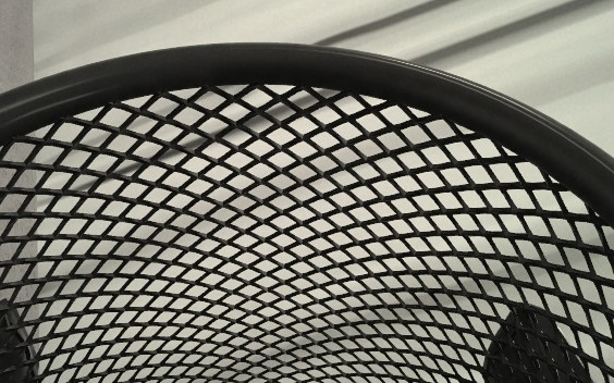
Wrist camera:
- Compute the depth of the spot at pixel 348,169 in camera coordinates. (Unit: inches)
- I'd estimate 3.7 in.
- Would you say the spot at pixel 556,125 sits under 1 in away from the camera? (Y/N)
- N
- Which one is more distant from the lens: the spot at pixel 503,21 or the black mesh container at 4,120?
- Farther: the spot at pixel 503,21
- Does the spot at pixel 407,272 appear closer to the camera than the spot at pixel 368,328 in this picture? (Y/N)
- Y
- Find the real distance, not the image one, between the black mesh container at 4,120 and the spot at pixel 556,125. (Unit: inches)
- The distance is about 2.5 in.
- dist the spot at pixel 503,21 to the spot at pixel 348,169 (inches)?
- About 28.5 in.
